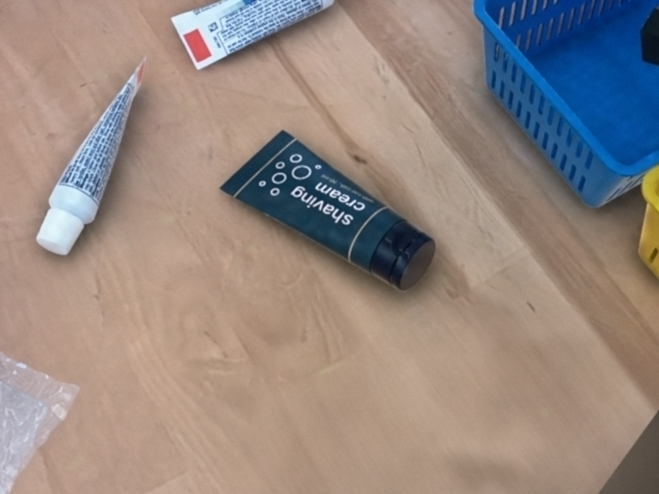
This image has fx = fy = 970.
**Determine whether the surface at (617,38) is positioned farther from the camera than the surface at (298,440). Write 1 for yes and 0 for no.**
1

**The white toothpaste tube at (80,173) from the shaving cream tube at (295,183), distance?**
About 98 mm

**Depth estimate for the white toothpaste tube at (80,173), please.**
About 439 mm

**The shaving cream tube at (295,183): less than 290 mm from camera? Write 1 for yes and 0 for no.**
0

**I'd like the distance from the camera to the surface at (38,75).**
About 494 mm

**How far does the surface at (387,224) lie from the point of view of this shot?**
About 429 mm

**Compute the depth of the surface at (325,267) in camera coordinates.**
About 451 mm

